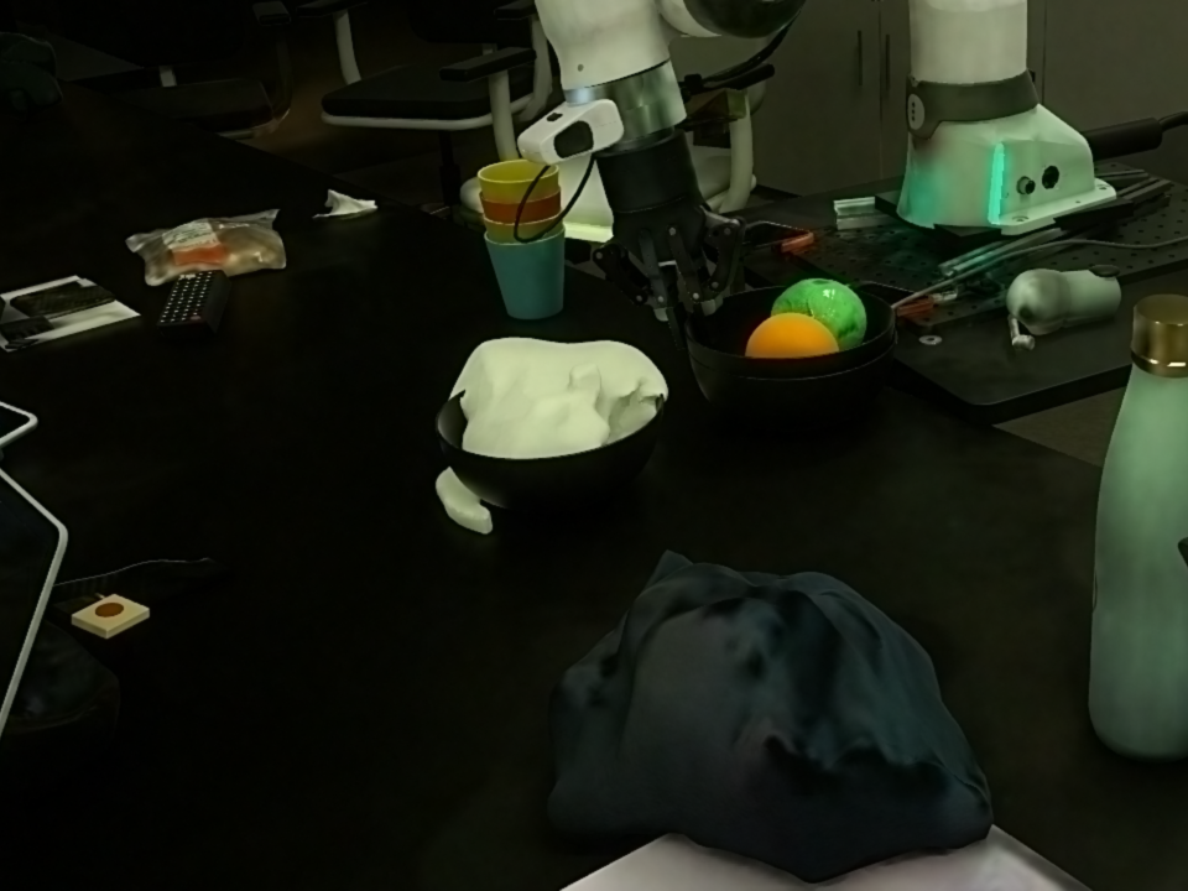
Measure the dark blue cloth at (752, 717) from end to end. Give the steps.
Actual size ~ 22.0 cm
Edge pixels: (554, 685), (974, 754)
Apparent size = sqrt((974 - 554)**2 + (754 - 685)**2) = 426 px
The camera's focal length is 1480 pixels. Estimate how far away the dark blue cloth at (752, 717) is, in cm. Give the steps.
Distance = focal length * actual size / apparent size = 1480 * 22.0 / 426 = 76.4 cm
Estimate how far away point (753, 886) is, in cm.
71.1
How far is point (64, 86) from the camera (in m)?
2.66
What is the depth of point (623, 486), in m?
1.09
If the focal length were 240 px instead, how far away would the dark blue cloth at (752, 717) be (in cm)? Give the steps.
Distance = focal length * actual size / apparent size = 240 * 22.0 / 426 = 12.4 cm
